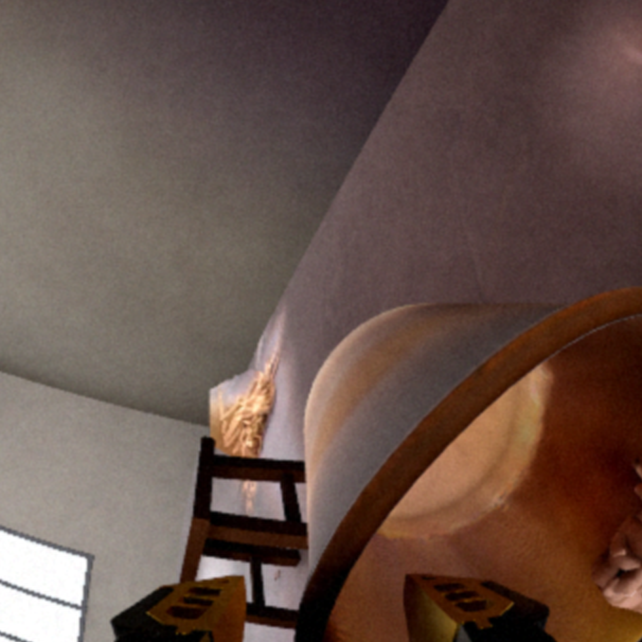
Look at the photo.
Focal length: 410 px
The forward distance from the fingertips along the gripper's axis to point (x=374, y=635) is 60 mm.
Depth-wise, along the approach, point (x=398, y=616) lies in front of the fingers by 89 mm.
Laterally, point (x=374, y=635) lies away from the gripper tips by 34 mm right.
Relative to the jaws, the side-to-side position of point (x=398, y=616) is 55 mm right.
